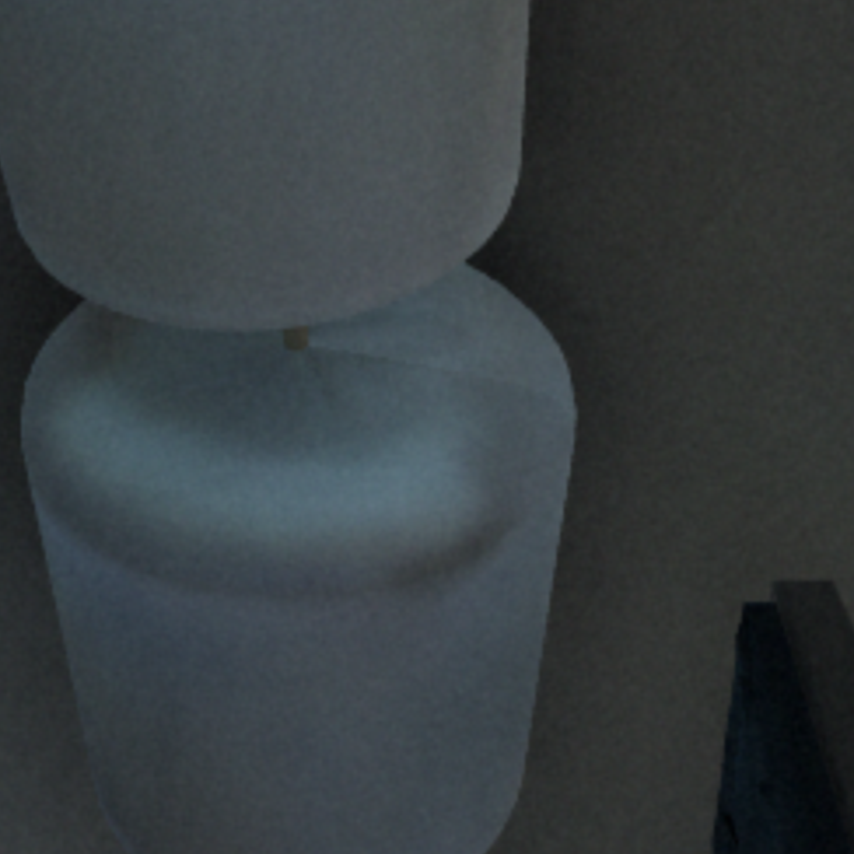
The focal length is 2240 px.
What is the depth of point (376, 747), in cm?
15.0
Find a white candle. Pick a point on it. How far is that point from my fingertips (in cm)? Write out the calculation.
Where the fingertips would meet: at (260, 740), depth ≈ 15.1 cm
White candle: at (337, 554), depth ≈ 13.9 cm
Ahead = object depth − fingertip depth = 13.9 − 15.1 = -1.2 cm
Right of the fingertips ≈ 0.5 cm
Down from the fingertips ≈ -1.3 cm
Total distance = √(ahead² + right² + down²) = √((-1.2)² + 0.5² + (-1.3)²) = 1.8 cm
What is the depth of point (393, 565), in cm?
13.9
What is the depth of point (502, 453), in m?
0.14
